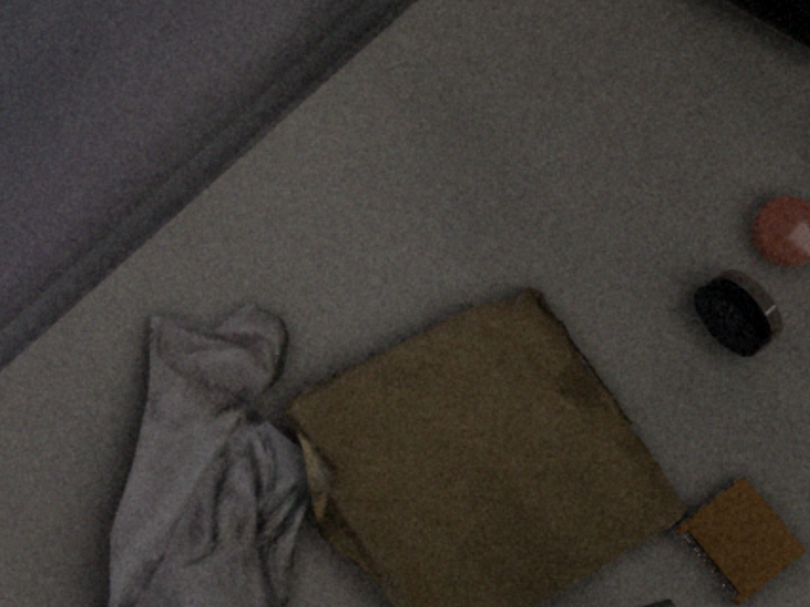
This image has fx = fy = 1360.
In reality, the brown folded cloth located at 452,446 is 24cm wide.
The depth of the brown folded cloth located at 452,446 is 101cm.
